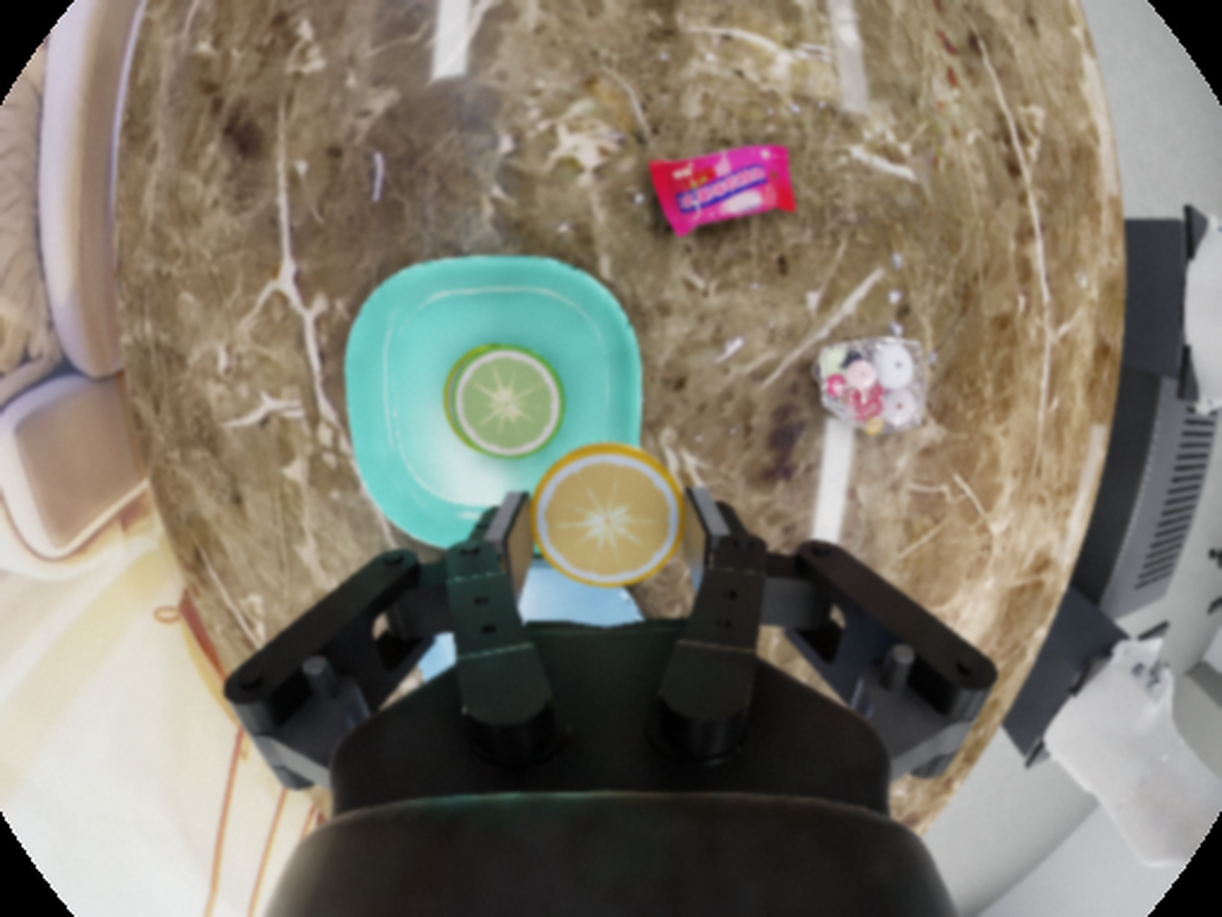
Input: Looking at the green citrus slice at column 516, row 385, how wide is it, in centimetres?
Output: 5.0 cm.
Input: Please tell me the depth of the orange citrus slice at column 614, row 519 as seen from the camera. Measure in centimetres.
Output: 15.4 cm.
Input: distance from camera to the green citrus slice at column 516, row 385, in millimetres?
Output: 199 mm.
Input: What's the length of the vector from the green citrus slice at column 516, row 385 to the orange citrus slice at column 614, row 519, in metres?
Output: 0.079 m.
